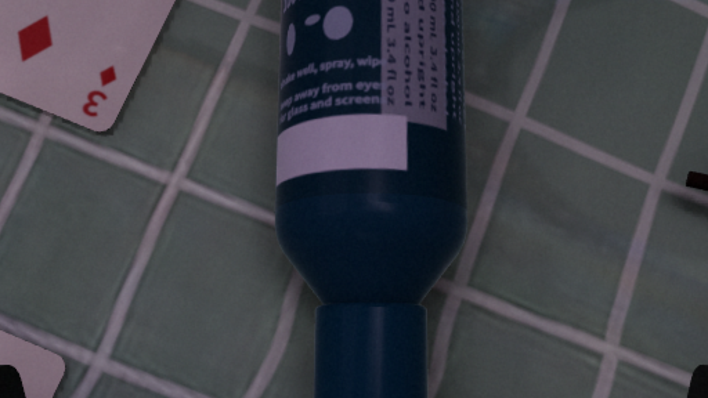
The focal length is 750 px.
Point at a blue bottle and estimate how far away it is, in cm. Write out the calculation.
Pixel: (380, 49)
Opposite edges: (275, 176), (467, 176)
Size in pixels = 467 − 275 = 192 px
True size ≈ 4.0 cm
Distance from the camera = focal length × true size ÷ size in pixels = 750 × 4.0 ÷ 192 = 15.6 cm
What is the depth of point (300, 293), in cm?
18.6
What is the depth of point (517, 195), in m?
0.190
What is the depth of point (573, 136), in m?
0.194
